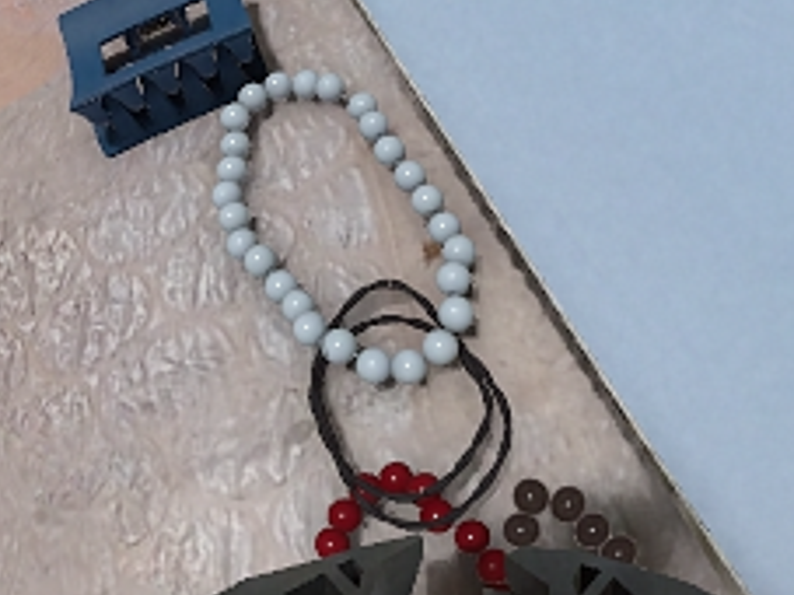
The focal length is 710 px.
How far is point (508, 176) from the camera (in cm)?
21.6
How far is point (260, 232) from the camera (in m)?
0.211
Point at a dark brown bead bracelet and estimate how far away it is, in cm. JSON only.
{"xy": [526, 491], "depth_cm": 18.3}
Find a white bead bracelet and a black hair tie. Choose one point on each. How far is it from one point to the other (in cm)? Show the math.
White bead bracelet: at (452, 309), depth ~ 19.0 cm
Black hair tie: at (351, 481), depth ~ 18.1 cm
Difference in the image plane ~ 5.2 cm
Depth difference = 19.0 - 18.1 = 0.9 cm
Total distance = sqrt(difference in the image plane**2 + depth difference**2) = sqrt(5.2**2 + 0.9**2) = 5.3 cm
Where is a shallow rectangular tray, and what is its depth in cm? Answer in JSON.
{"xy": [659, 50], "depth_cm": 23.3}
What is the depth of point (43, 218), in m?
0.212
